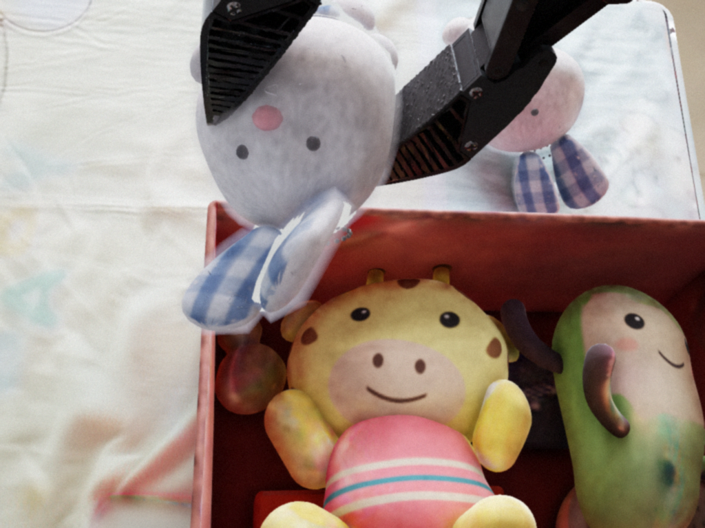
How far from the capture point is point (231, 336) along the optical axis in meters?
0.452

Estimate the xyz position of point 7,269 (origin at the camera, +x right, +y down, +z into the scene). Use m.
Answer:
(-0.205, 0.003, 0.493)

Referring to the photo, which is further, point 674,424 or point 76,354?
point 76,354

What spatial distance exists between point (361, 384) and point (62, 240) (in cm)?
22.1

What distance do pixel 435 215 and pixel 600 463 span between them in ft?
0.474

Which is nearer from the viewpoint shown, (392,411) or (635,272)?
(392,411)

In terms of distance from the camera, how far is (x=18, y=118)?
53.5cm

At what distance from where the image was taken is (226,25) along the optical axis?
10.09 inches

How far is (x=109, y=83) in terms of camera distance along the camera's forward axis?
0.557 m

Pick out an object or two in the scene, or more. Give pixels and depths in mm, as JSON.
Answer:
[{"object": "green plush toy", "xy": [655, 430], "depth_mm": 397}]

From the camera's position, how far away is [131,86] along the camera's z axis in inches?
21.97

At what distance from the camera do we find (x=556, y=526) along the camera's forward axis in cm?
46.7

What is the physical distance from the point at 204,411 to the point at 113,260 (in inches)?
7.43

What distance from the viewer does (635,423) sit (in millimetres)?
399

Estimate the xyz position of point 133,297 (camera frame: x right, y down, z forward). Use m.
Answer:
(-0.131, 0.020, 0.497)

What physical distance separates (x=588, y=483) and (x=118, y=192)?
1.071ft

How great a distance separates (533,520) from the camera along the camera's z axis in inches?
14.11

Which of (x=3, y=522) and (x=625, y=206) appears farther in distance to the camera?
(x=625, y=206)
